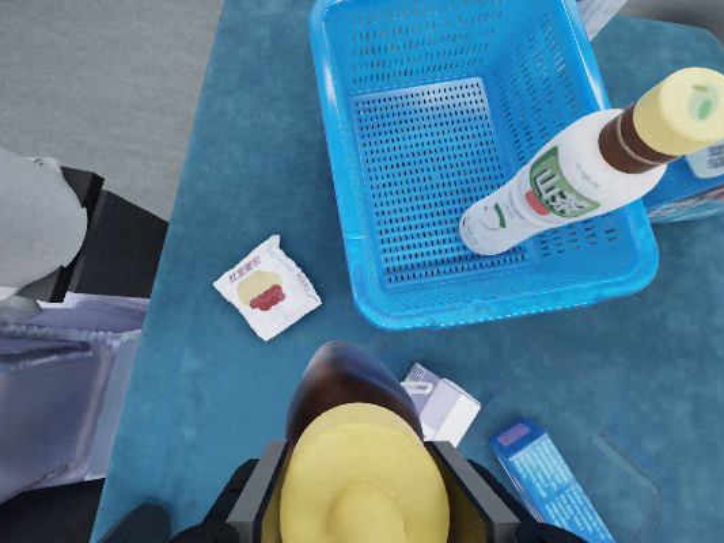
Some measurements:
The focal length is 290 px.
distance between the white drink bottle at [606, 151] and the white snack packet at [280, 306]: 299mm.
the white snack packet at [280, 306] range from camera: 325mm.
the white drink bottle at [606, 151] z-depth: 188mm.
